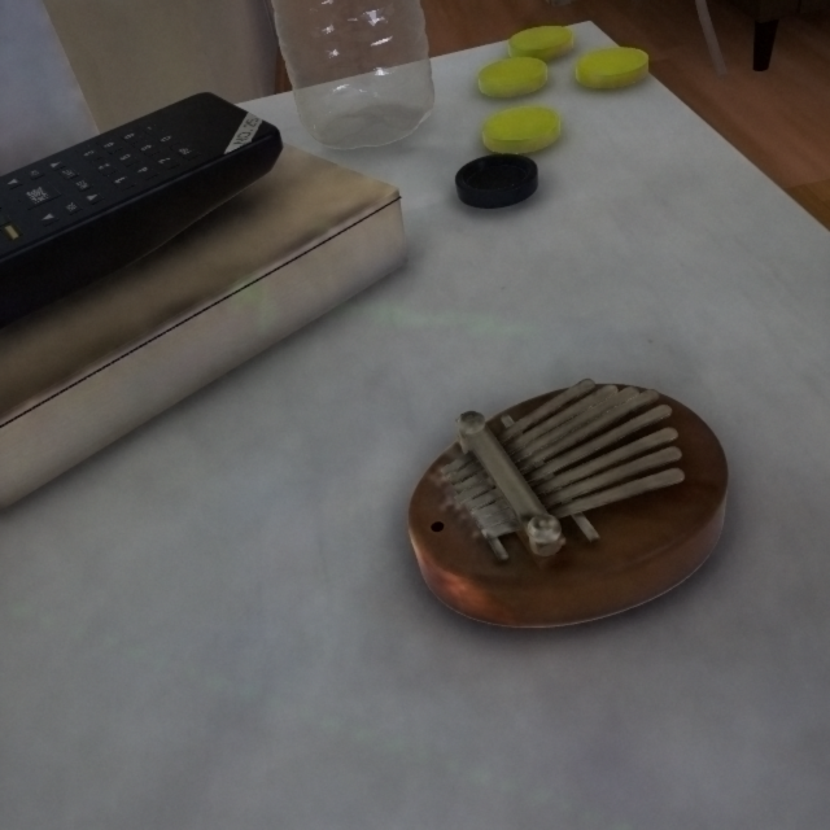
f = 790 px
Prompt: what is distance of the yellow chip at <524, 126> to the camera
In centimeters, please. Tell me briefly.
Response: Approximately 32.6 centimetres.

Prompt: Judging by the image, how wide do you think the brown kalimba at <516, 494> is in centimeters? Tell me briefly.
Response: 6.8 centimetres, roughly.

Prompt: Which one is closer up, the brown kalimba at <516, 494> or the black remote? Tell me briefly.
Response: The brown kalimba is nearer the lens.

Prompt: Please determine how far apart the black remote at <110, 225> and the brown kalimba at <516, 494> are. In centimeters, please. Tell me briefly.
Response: The distance is about 14.8 centimetres.

